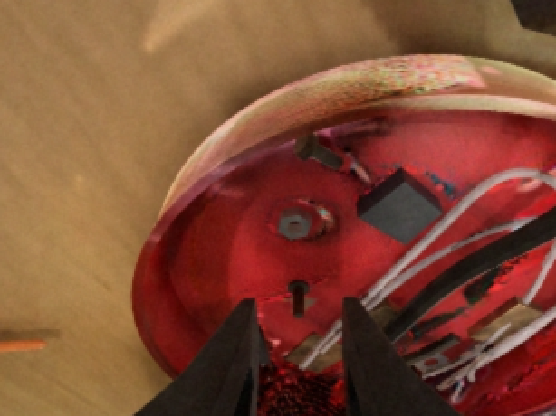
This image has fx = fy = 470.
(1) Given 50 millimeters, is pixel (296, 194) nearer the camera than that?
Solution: no
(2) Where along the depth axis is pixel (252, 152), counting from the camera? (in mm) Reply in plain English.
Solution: Looks like 69 millimeters.
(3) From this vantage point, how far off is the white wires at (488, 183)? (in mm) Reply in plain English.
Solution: Depth: 90 millimeters.
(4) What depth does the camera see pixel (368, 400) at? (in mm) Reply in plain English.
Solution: The camera is 67 millimeters from pixel (368, 400).
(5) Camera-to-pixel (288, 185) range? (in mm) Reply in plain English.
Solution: The depth is 95 millimeters.
